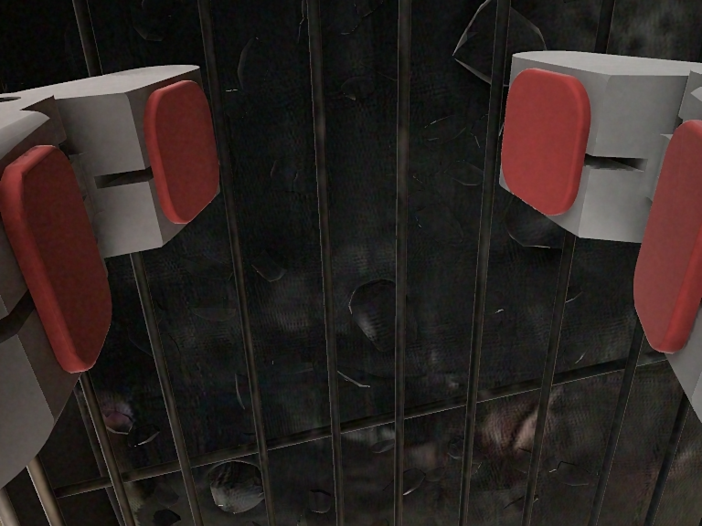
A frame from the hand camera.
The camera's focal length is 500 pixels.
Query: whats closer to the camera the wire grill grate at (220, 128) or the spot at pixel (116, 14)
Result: the wire grill grate at (220, 128)
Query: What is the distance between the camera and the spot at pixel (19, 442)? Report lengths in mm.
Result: 62 mm
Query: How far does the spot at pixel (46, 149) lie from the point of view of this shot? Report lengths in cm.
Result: 6.8 cm
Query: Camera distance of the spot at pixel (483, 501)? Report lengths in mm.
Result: 268 mm
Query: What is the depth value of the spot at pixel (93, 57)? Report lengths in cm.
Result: 12.1 cm
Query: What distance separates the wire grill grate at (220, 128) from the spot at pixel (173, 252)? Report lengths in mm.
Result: 86 mm
